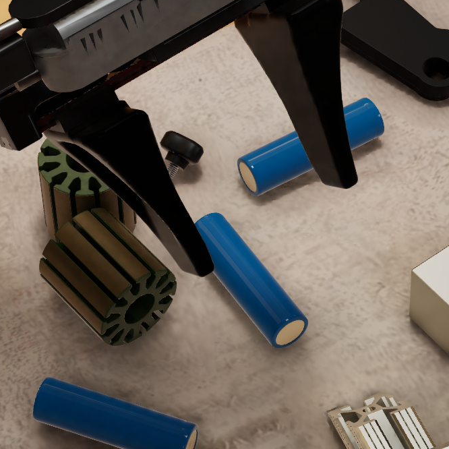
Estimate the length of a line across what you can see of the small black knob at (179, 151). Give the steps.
True size: about 1.7 cm
Opposite edges: (167, 131), (188, 165)
Size in the image = sqrt((188 - 167)^2 + (165 - 131)^2) = 40 px
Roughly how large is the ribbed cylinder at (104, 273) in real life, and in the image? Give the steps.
True size: about 5.7 cm
Opposite edges: (59, 228), (155, 324)
Size in the image = sqrt((155 - 59)^2 + (324 - 228)^2) = 136 px
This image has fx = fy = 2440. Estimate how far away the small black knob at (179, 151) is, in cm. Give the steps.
Depth = focal length * true size / size in the image = 2440 * 1.7 / 40 = 103.7 cm
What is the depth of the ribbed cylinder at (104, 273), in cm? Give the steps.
Depth = focal length * true size / size in the image = 2440 * 5.7 / 136 = 102.3 cm
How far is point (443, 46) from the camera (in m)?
1.092
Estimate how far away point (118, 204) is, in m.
1.034
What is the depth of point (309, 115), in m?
0.871
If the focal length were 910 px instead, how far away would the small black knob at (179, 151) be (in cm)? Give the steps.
Depth = focal length * true size / size in the image = 910 * 1.7 / 40 = 38.7 cm
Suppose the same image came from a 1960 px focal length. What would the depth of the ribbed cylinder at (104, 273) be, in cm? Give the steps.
Depth = focal length * true size / size in the image = 1960 * 5.7 / 136 = 82.1 cm
